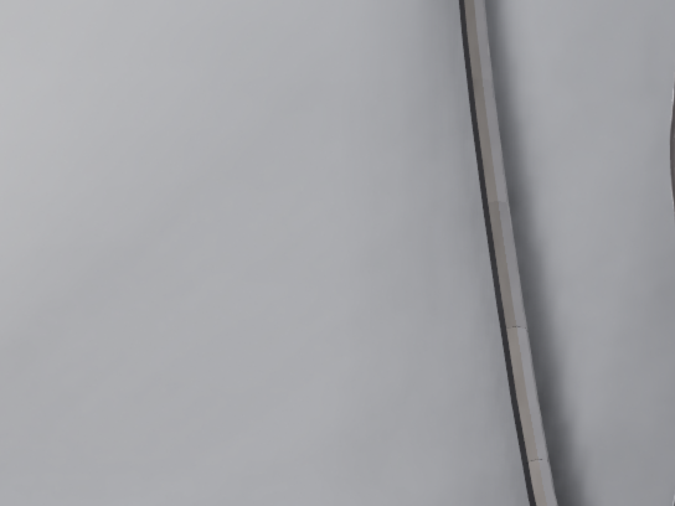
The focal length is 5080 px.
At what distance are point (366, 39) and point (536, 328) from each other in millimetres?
91

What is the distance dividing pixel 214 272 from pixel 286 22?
7.5 cm

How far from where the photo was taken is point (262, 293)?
47.20 inches

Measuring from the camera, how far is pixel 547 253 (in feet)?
3.966

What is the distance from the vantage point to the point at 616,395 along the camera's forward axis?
46.78 inches

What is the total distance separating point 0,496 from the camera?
1.165 meters

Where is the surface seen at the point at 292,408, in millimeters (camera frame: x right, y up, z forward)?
(-11, -36, 1182)

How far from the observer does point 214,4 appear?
1.244m

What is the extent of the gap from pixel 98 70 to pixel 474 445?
0.137m

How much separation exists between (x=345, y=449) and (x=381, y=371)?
2.3cm

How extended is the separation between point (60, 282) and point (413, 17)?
116 millimetres

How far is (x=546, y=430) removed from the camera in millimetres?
1182

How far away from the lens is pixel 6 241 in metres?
1.204

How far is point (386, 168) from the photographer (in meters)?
1.220

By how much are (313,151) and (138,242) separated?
0.050 metres

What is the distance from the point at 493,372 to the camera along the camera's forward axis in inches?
46.85

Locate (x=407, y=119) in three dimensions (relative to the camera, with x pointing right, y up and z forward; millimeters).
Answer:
(17, 32, 1228)

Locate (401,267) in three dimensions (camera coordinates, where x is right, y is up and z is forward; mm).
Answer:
(15, -3, 1205)
